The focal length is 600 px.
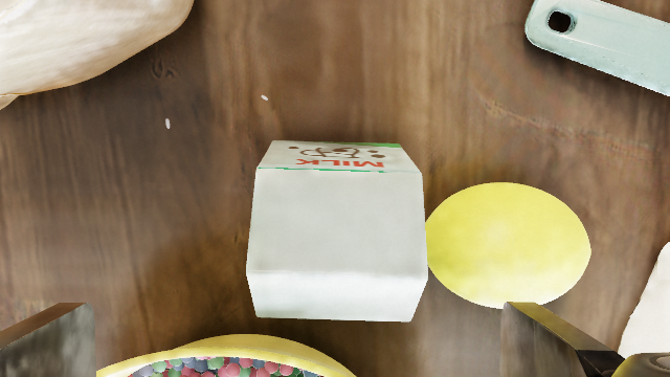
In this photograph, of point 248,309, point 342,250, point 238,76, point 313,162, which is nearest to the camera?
point 342,250

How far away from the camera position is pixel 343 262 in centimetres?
16.9

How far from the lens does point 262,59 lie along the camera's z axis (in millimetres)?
229

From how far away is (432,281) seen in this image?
0.826ft

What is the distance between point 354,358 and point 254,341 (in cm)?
5.8

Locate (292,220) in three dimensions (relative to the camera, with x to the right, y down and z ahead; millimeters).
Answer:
(-12, 9, 175)

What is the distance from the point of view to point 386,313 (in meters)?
0.191

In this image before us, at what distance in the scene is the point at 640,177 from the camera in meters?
0.241

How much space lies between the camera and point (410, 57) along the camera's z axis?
229 millimetres

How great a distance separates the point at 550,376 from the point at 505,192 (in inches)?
5.13

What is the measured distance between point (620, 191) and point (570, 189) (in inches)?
0.80

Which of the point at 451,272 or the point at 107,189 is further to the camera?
the point at 107,189

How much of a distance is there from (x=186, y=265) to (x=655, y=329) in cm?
19.9

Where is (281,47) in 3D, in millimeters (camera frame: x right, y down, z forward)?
(-20, -53, 228)

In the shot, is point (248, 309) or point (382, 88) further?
point (248, 309)

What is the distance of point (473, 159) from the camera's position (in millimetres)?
239

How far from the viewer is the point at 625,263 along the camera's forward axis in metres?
0.250
